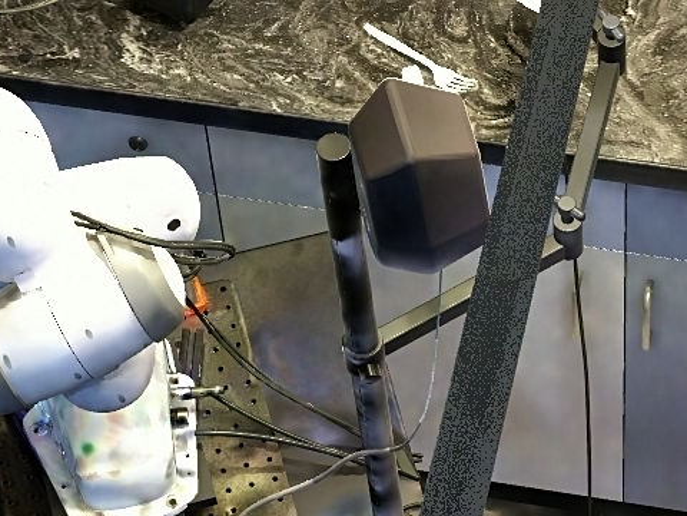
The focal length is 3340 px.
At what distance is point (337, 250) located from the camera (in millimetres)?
3059

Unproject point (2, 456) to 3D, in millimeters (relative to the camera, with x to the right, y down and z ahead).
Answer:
(-367, 213, 3585)

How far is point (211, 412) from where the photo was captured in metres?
3.599

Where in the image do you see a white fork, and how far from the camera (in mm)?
(441, 76), 3771 mm

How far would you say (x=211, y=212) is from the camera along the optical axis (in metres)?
3.981

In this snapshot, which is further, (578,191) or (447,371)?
(447,371)

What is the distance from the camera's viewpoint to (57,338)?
115.41 inches

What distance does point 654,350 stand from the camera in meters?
4.012

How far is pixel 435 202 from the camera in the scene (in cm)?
290.3

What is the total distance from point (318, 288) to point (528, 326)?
1.369ft

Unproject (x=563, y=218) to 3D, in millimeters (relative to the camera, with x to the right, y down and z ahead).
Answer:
(213, -38, 3241)

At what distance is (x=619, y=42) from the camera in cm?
332.7

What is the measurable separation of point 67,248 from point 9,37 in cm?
95.3

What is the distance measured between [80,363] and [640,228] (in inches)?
41.22

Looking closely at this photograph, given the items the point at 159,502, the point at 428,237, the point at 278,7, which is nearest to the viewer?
the point at 428,237

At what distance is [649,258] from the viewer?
12.669 feet

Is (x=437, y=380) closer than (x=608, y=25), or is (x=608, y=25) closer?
(x=608, y=25)

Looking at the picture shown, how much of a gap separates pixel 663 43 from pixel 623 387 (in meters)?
0.508
